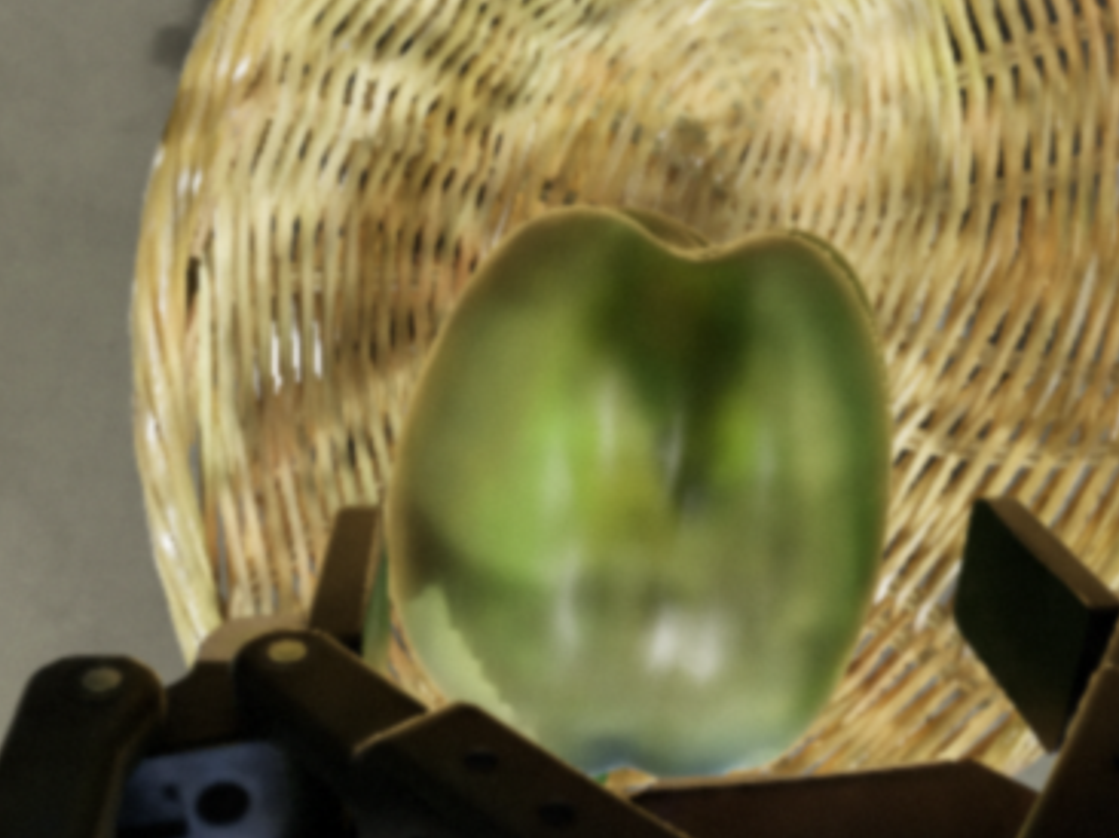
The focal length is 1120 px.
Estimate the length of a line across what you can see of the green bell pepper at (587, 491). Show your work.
Actual span ≈ 7.1 cm
Endpoints: (391, 465), (885, 532)
Span in the image = √((885 - 391)² + (532 - 465)²) = 499 px
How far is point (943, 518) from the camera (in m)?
0.192
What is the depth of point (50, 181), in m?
0.202
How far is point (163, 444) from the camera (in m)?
0.152
